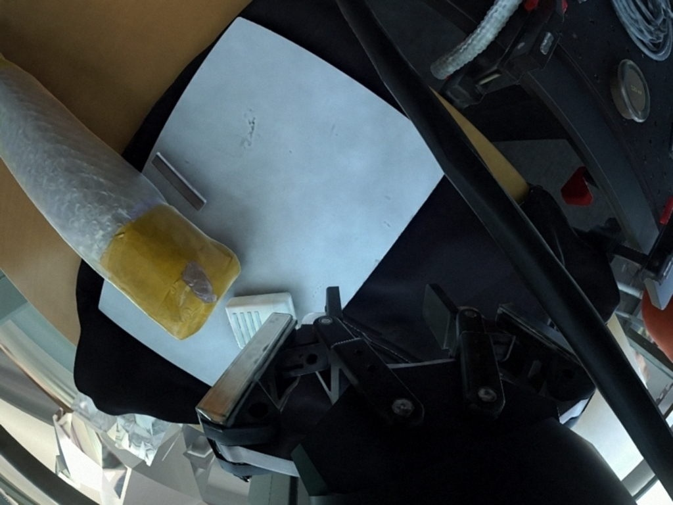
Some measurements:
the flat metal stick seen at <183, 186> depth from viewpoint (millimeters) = 198
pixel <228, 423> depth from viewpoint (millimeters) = 66
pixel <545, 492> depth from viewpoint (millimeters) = 25
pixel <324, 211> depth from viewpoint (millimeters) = 212
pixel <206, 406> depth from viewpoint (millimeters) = 67
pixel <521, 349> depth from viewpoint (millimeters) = 114
